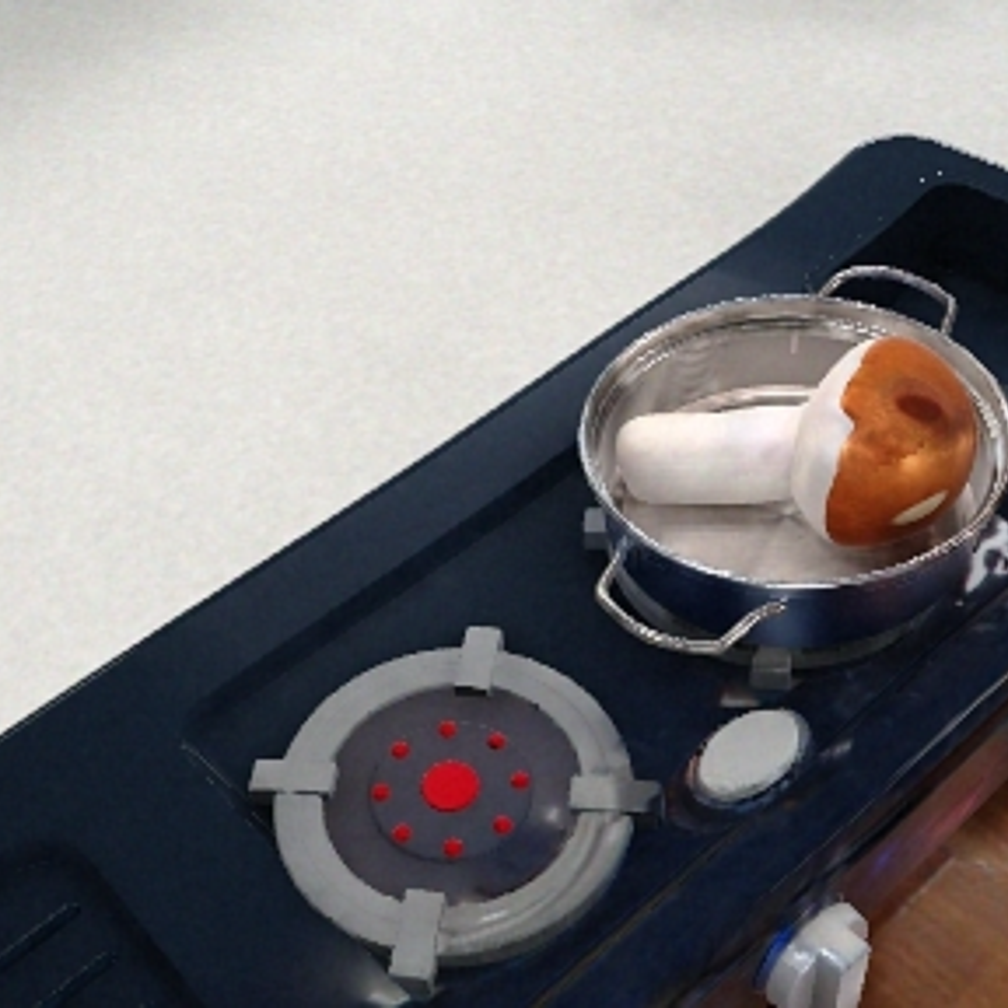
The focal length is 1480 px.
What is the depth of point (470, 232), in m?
1.73
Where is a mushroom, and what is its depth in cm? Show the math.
Pixel: (897, 463)
Edge pixels: (696, 503), (974, 409)
Span in the image = √((974 − 696)² + (503 − 409)²) = 293 px
True span ≈ 6.7 cm
Depth = focal length × true span / span in the image = 1480 × 6.7 / 293 = 33.8 cm
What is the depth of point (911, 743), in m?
0.33
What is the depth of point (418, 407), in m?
1.52
